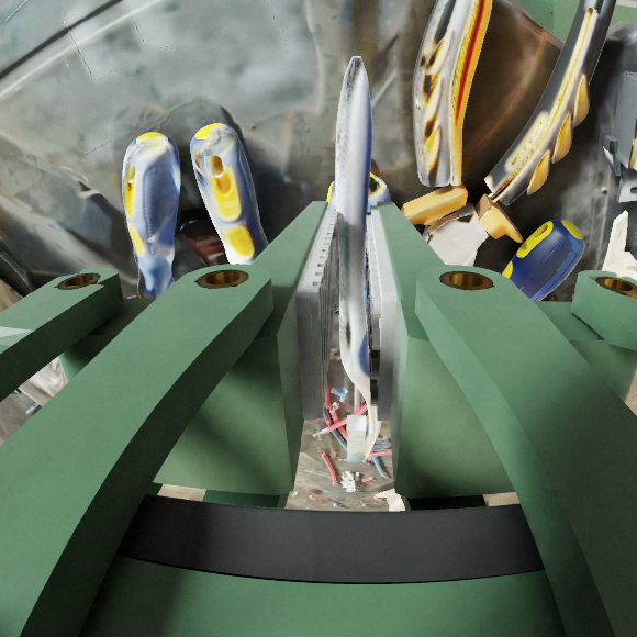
Prompt: What depth does the camera see the screwdriver @ (155,236) at?
Response: approximately 7.2 in

Prompt: Please report the distance between the lens and the spot at pixel (44,389).
Response: approximately 11.4 in

Prompt: From this vantage point, how far off is the spot at pixel (134,278)?
Response: approximately 9.2 in

